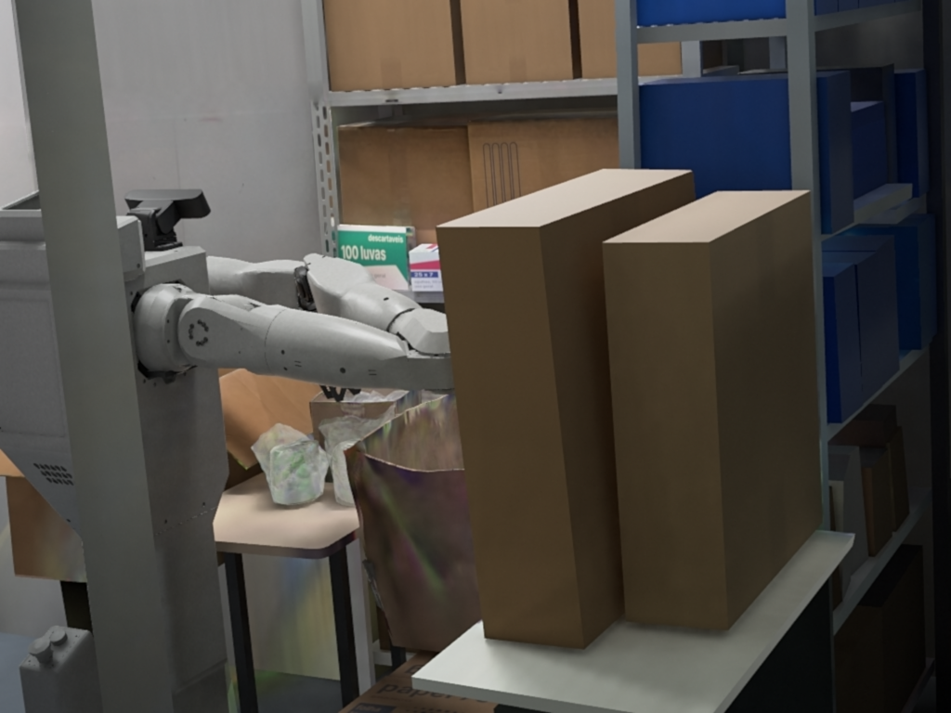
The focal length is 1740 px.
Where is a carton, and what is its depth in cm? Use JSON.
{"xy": [713, 360], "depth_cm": 234.1}
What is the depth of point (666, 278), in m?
2.34
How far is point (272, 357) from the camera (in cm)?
282.9
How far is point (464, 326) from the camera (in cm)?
237.4
